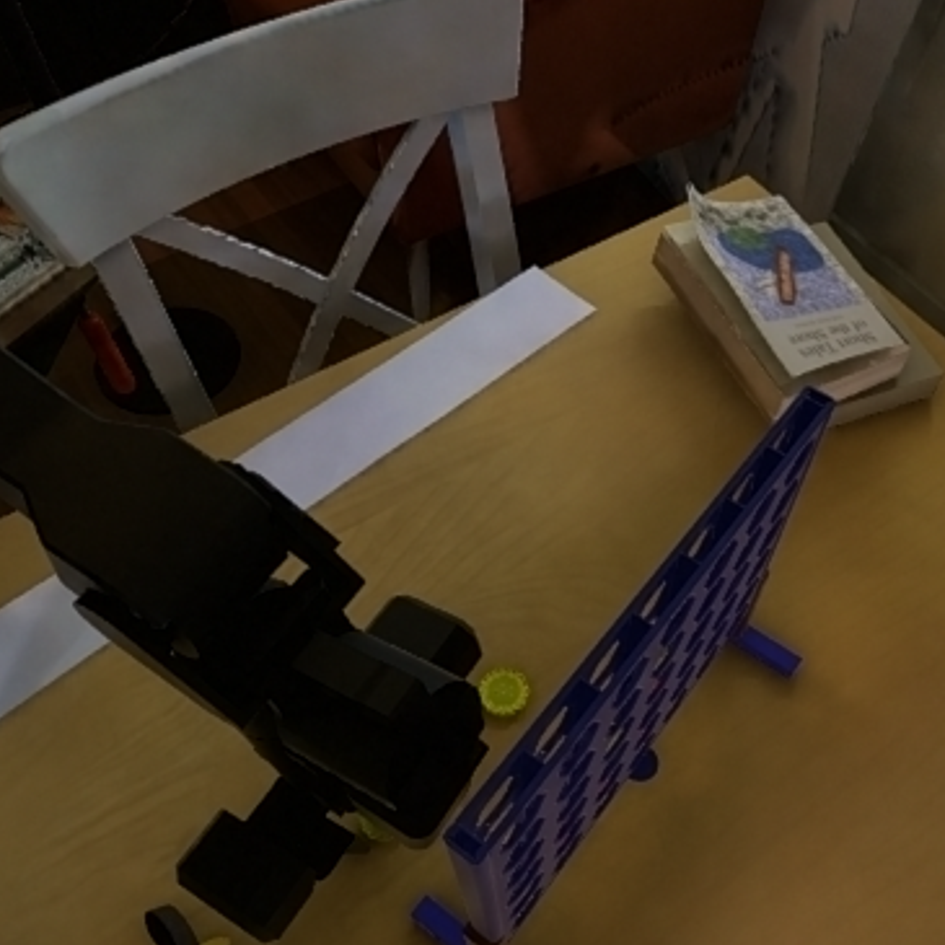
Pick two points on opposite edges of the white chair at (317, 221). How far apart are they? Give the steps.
Real size ≈ 26.7 cm
Edge pixels: (231, 34), (365, 325)
Apparent size = sqrt((365 - 231)^2 + (325 - 34)^2) = 320 px
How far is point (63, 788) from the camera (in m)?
0.567
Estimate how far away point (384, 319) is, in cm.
91.2
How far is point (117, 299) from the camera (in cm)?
72.7
